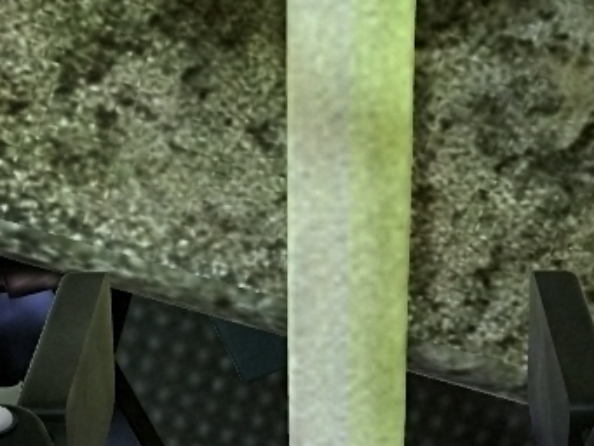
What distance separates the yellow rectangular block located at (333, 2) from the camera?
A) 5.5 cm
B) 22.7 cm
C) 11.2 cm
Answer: B) 22.7 cm
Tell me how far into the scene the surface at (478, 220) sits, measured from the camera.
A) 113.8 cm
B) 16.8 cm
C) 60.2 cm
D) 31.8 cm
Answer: D) 31.8 cm
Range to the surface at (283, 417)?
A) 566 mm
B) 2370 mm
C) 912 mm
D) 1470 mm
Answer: D) 1470 mm
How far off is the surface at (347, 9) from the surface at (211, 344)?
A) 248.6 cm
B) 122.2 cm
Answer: B) 122.2 cm
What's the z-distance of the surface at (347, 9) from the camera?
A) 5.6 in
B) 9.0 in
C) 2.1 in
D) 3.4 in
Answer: B) 9.0 in
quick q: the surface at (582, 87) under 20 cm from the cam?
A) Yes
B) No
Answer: B) No
